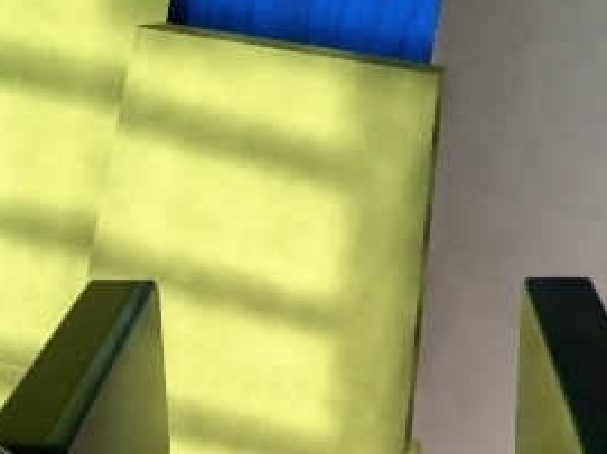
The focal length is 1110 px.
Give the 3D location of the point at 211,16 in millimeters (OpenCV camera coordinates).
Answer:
(-15, -35, 186)

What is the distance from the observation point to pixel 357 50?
186 mm

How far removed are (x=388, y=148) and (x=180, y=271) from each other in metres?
0.04

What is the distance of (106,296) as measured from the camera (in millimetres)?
109

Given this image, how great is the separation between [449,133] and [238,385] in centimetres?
11.4

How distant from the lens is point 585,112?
0.28m

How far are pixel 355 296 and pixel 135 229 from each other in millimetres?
39

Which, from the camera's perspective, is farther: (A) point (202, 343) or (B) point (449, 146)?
(B) point (449, 146)

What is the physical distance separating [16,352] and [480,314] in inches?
5.49

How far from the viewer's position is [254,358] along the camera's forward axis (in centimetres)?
19.6

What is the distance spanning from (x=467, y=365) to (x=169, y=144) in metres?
0.14

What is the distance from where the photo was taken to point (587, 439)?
0.08m

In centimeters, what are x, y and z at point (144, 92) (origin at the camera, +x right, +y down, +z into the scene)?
(-2.6, -2.2, 18.5)

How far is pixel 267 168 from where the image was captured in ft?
0.61

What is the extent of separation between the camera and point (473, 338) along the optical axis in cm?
29.9

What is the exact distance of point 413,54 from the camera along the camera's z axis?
18.5cm

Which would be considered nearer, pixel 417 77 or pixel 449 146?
pixel 417 77

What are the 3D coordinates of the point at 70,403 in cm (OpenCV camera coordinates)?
(-1.8, 1.4, 8.7)

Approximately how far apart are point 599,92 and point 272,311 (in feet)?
0.42

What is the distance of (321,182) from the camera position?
18.7 centimetres
